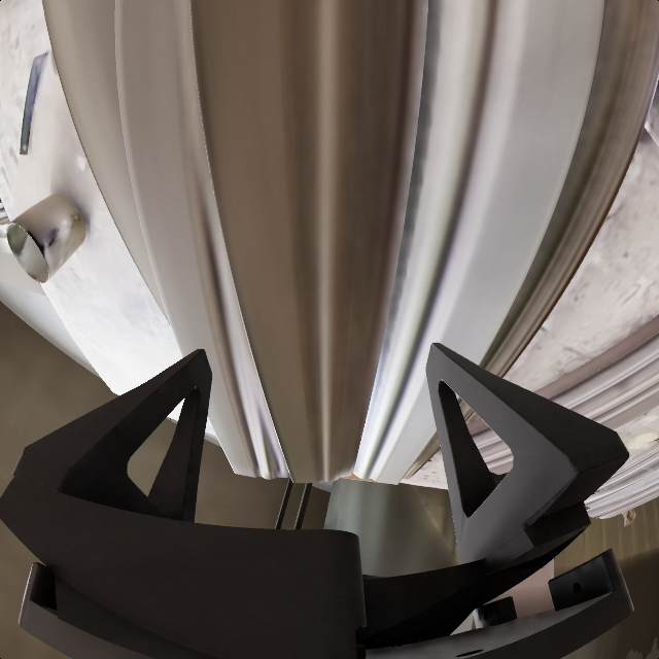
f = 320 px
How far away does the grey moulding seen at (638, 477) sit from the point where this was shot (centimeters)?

29.6

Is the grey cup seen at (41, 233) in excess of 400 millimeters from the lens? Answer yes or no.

No.

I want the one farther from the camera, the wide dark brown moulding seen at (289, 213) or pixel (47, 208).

pixel (47, 208)

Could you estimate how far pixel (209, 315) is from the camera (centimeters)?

16.6

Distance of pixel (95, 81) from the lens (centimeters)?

8.7

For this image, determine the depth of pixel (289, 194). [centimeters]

10.7

